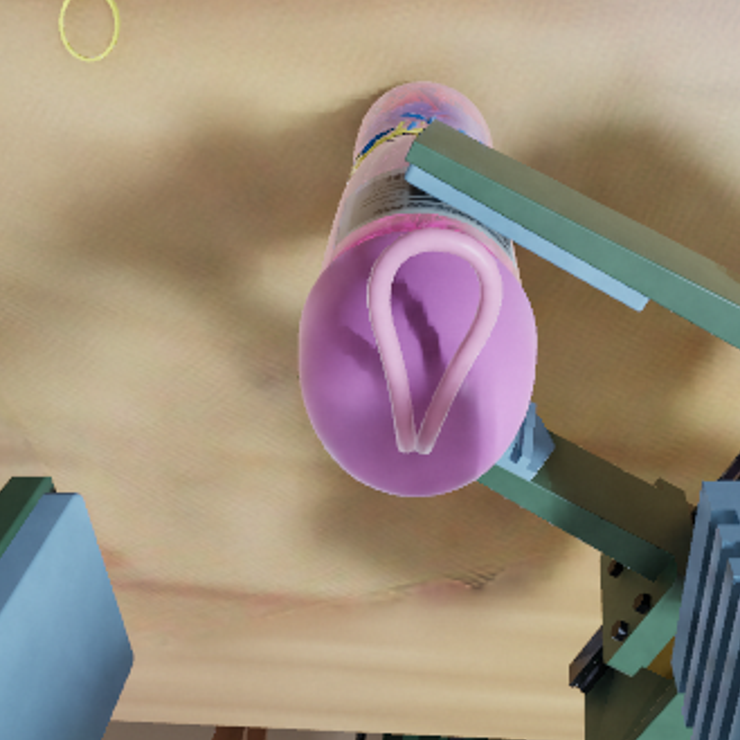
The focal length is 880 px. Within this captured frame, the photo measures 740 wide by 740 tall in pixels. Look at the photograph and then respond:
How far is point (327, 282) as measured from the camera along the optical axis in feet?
0.426

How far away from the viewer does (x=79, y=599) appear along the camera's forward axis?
3.20 inches

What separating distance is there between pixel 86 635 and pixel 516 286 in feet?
0.252

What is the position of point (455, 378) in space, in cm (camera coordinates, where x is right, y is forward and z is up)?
(1.1, 10.7, -0.1)

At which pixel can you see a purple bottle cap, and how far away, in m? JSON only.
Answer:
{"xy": [390, 336], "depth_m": 0.104}

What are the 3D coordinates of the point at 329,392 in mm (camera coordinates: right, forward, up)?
(-5, 117, -3)

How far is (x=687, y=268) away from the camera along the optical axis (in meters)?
0.146

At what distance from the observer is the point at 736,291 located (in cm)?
14.7

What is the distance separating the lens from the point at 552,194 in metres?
0.150

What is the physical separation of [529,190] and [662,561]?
7.5 cm

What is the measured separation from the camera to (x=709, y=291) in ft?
0.457

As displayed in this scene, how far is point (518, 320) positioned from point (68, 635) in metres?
0.072

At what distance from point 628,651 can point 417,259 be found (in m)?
0.092

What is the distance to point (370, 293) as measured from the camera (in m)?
0.101

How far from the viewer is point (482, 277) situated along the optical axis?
0.321ft
